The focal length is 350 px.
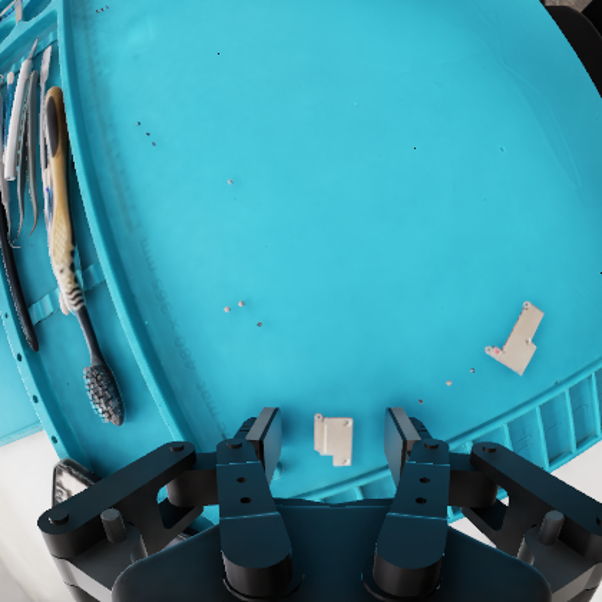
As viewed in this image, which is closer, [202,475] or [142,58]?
[202,475]

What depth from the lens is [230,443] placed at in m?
0.104

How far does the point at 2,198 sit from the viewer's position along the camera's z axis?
15.3 cm

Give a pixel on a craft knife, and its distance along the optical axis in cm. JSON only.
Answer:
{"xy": [13, 136], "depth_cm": 14.9}

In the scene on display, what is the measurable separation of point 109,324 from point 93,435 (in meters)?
0.064

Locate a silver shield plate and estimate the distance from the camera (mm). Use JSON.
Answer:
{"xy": [336, 436], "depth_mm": 149}

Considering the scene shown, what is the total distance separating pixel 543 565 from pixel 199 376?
0.146 m

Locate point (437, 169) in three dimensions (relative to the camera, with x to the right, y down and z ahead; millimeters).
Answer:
(59, -58, 140)

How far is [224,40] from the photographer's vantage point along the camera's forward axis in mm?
144

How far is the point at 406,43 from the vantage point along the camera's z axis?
13.7cm

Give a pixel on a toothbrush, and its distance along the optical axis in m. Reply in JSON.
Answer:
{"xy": [59, 222], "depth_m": 0.143}

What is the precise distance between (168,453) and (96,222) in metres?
0.109

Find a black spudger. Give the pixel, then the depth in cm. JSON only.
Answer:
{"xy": [26, 318], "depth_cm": 15.4}

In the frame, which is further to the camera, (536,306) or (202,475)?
(536,306)

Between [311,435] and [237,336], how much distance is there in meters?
0.055

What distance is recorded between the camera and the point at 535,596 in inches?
1.39

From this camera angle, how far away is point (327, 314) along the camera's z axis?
0.148 m

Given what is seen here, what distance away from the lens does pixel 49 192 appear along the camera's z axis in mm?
150

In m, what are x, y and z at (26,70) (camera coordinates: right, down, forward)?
(-0.180, -0.150, 0.147)

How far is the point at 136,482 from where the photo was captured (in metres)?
0.079
